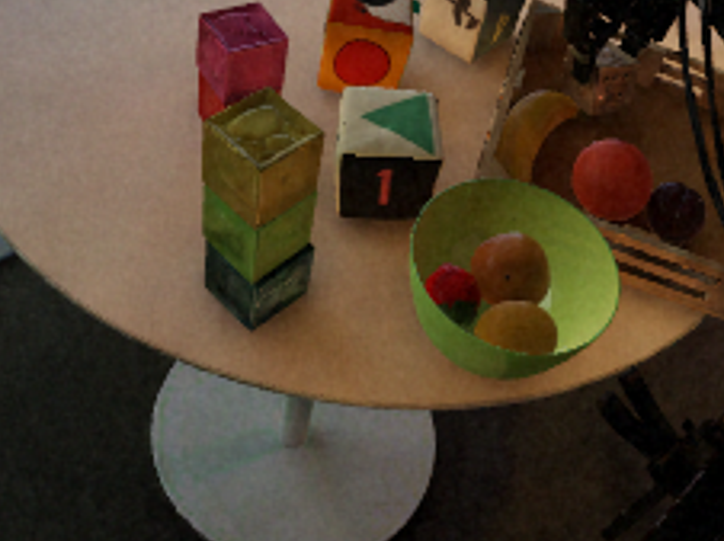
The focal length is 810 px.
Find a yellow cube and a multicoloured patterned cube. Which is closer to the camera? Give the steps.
Yellow cube: pixel (267, 145), depth ≈ 46.9 cm
Multicoloured patterned cube: pixel (373, 33), depth ≈ 69.6 cm
Depths: 46.9 < 69.6
Closer to the camera: yellow cube
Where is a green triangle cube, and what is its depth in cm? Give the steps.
Location: (382, 136)
Endpoints: (390, 89), (390, 220)
Apparent size = 220 − 89 = 131 px
Physical size ≈ 10.4 cm
Depth = focal length × physical size / apparent size = 810 × 10.4 / 131 = 64.3 cm
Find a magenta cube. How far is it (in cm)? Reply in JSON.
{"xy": [241, 46], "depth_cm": 61.0}
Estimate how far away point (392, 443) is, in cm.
164.5
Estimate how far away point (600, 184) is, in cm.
66.2
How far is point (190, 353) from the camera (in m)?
0.546
